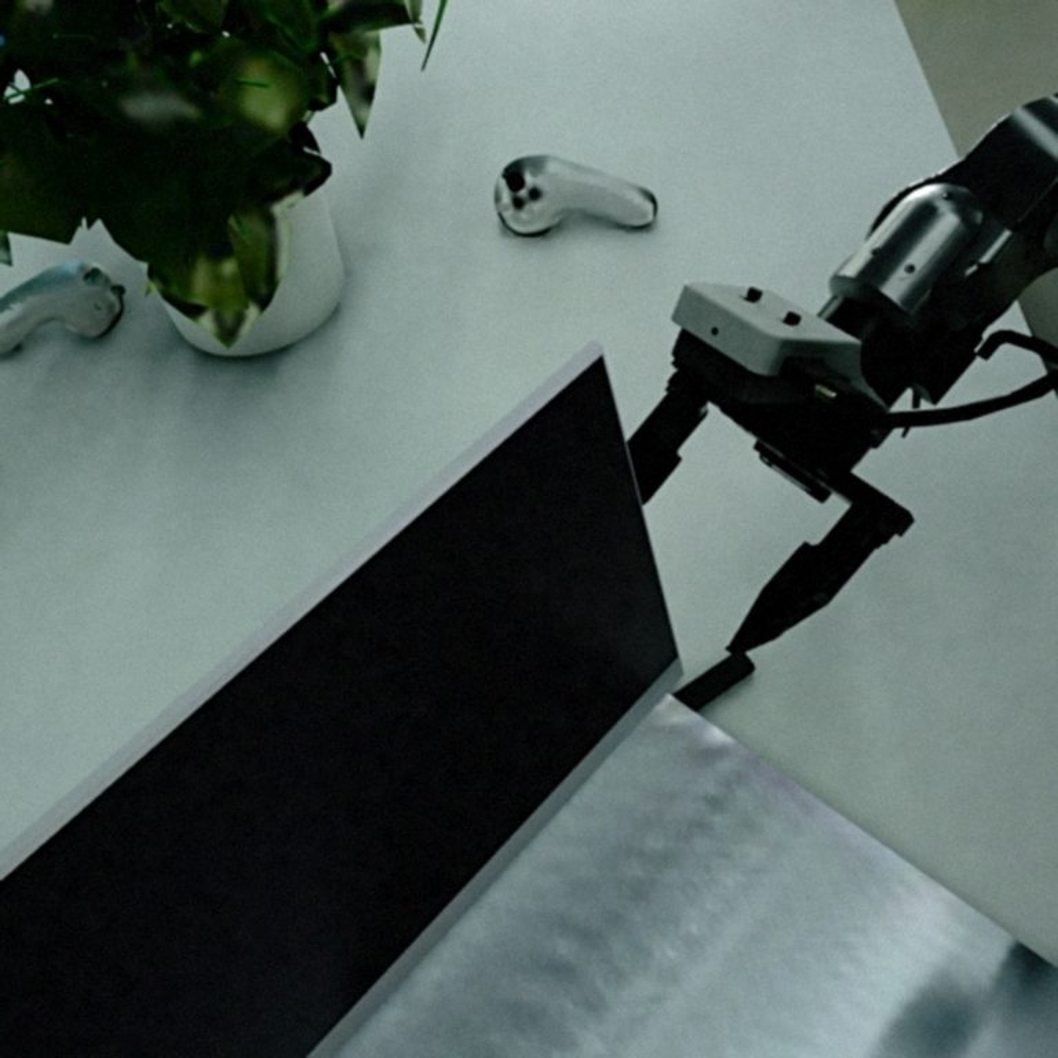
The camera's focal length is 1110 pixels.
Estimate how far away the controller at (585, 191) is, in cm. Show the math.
Real size ~ 11.6 cm
Edge pixels: (494, 198), (643, 187)
Size in the image = sqrt((643 - 494)**2 + (198 - 187)**2) = 149 px
Distance = focal length * real size / size in the image = 1110 * 11.6 / 149 = 86.4 cm
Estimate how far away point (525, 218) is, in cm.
86.1
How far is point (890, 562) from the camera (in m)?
0.66
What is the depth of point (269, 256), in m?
0.75
